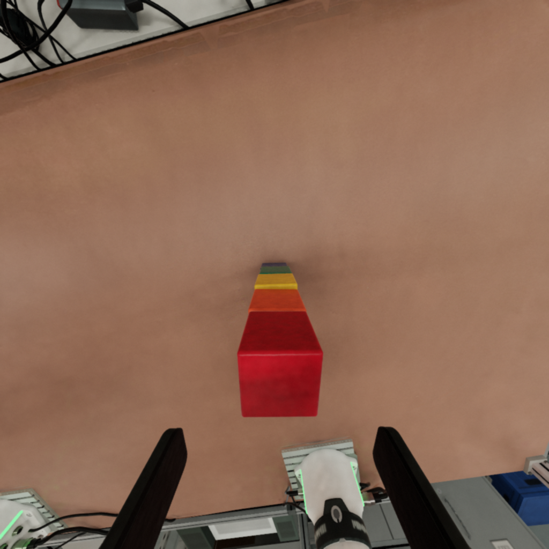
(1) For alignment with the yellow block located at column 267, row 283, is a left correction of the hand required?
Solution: Yes.
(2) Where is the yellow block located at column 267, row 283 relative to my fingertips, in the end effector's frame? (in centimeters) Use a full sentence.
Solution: In the end effector's own frame, reaching the yellow block located at column 267, row 283 takes a move of 1.0 cm to the left, 3.1 cm up and 11.9 cm forward.
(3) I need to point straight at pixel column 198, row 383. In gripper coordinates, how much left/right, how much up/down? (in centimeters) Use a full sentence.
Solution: The in-plane displacement from the gripper axis to pixel column 198, row 383 amounts to 19.7 cm to the left and 28.6 cm down.
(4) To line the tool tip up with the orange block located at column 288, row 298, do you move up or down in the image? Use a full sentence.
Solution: In the camera picture, the jaws need to travel toward the orange block located at column 288, row 298 by going up.
